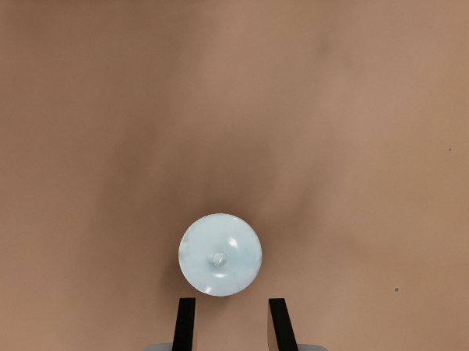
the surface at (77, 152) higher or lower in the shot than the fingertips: Higher.
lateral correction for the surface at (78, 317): Left.
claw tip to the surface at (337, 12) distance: 20.9 cm.
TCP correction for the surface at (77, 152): 10.5 cm to the left / 4.8 cm up.
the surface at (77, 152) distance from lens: 27.5 cm.
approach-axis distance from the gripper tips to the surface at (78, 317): 9.6 cm.
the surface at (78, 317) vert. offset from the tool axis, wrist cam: 6.9 cm down.
